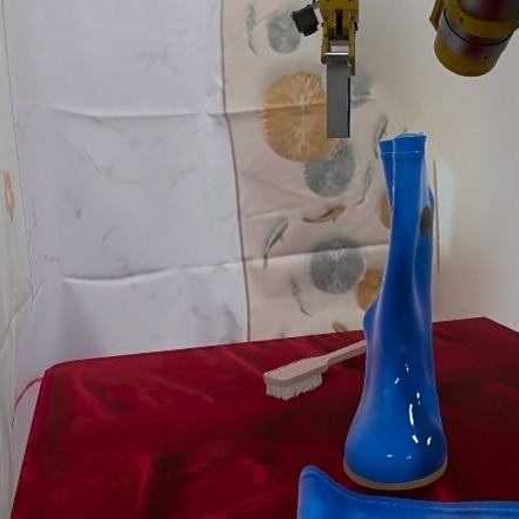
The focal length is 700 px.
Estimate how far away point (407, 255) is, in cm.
58.1
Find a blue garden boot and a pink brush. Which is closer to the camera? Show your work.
Blue garden boot: at (382, 448), depth ≈ 52.7 cm
Pink brush: at (286, 376), depth ≈ 73.7 cm
Depths: 52.7 < 73.7
Answer: blue garden boot
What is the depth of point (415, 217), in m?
0.574
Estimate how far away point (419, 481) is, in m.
0.530
